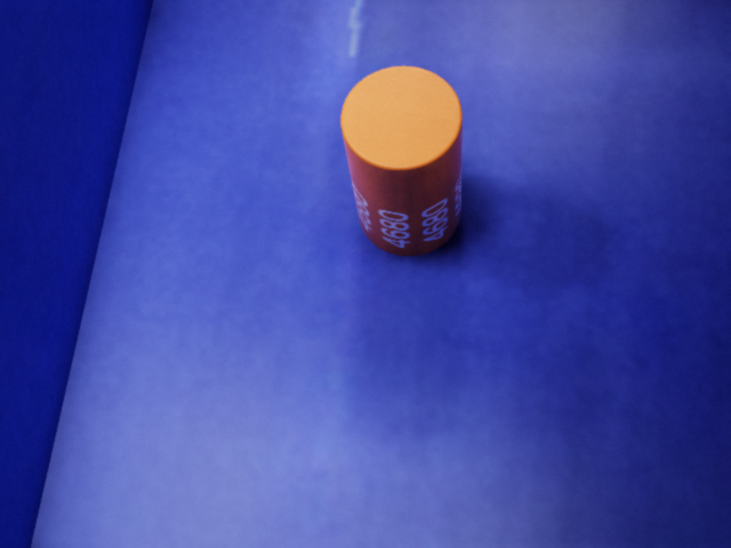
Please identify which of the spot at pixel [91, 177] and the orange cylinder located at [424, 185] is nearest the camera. the orange cylinder located at [424, 185]
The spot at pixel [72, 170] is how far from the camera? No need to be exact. approximately 0.41 m
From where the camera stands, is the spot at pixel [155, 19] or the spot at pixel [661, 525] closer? the spot at pixel [661, 525]
